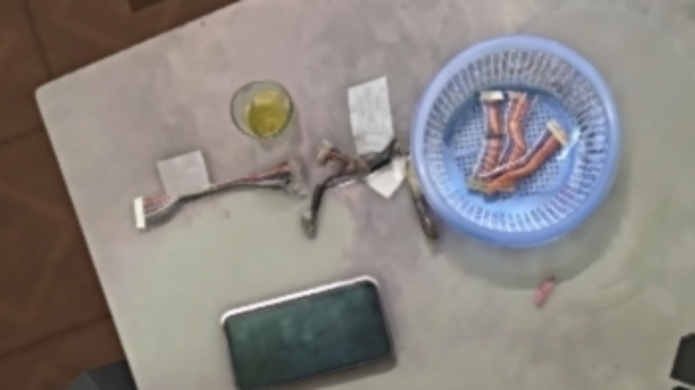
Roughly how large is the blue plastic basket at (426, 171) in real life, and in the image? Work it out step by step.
True size ≈ 19.3 cm
Edge pixels: (515, 35), (515, 247)
Size in pixels = 247 - 35 = 212 px
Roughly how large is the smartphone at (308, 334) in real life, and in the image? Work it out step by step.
True size ≈ 15.7 cm
Edge pixels: (228, 354), (388, 315)
Size in pixels = √((388 - 228)² + (354 - 315)²) = 165 px
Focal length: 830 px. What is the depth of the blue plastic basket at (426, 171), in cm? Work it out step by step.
Distance from the camera = focal length × true size / size in pixels = 830 × 19.3 / 212 = 75.6 cm
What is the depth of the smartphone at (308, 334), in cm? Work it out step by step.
Distance from the camera = focal length × true size / size in pixels = 830 × 15.7 / 165 = 79.0 cm
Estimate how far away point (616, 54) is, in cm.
79.8
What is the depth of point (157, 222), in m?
0.819
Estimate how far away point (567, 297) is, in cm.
78.0
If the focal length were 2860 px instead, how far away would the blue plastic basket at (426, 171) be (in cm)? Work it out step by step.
Distance from the camera = focal length × true size / size in pixels = 2860 × 19.3 / 212 = 260.4 cm
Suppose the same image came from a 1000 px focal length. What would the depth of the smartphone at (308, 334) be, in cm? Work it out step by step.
Distance from the camera = focal length × true size / size in pixels = 1000 × 15.7 / 165 = 95.2 cm
